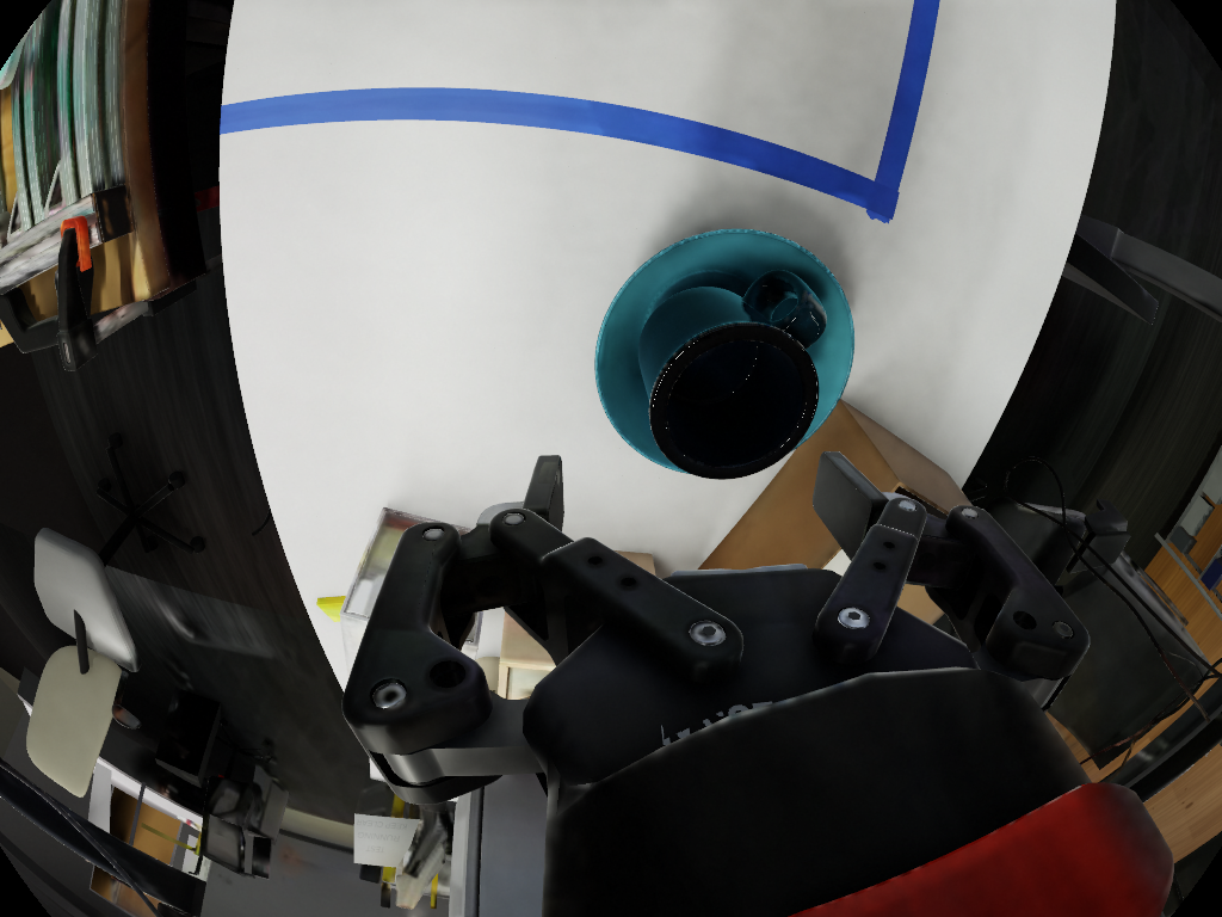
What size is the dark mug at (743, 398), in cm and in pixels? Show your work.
Actual size ≈ 12.2 cm
Endpoints: (722, 289), (758, 472)
Size in the image = sqrt((758 - 722)^2 + (472 - 289)^2) = 187 px
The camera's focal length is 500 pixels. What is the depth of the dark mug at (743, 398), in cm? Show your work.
Distance from the camera = focal length * actual size / size in the image = 500 * 12.2 / 187 = 32.6 cm
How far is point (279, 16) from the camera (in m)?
0.194
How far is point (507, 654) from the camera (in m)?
0.365
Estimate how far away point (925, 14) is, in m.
0.214
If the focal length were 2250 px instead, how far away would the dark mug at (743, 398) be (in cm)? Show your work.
Distance from the camera = focal length * actual size / size in the image = 2250 * 12.2 / 187 = 146.8 cm
